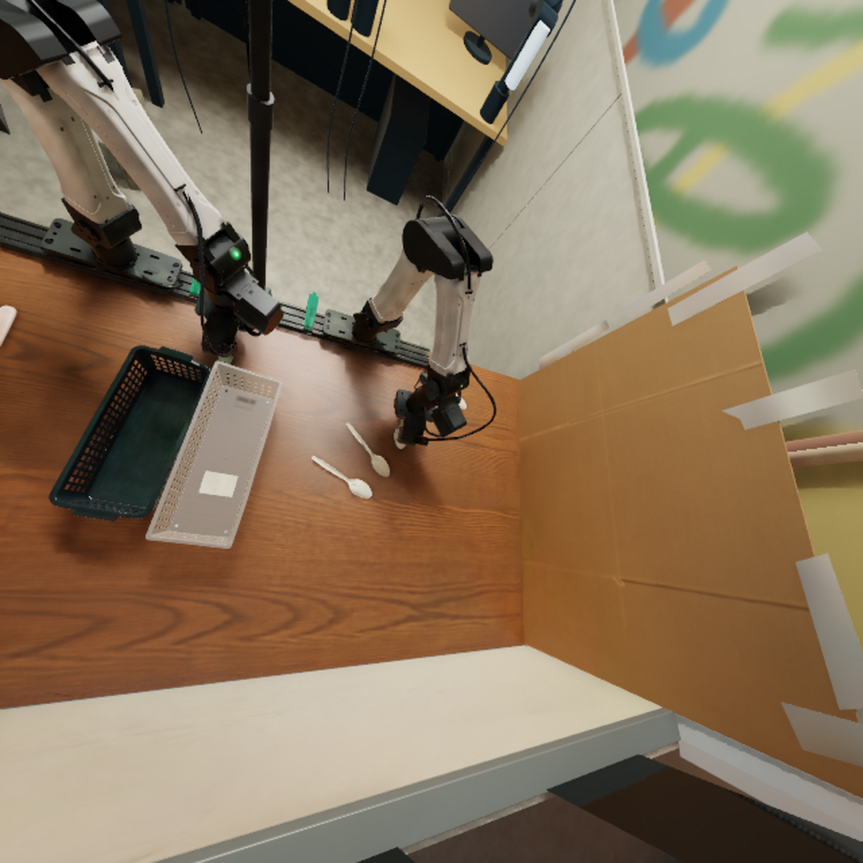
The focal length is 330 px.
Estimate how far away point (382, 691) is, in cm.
60.9
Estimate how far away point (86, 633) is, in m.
0.546
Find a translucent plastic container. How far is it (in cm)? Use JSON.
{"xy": [213, 478], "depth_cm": 67.1}
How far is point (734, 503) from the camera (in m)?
0.564
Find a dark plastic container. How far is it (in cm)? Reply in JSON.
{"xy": [127, 459], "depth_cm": 61.7}
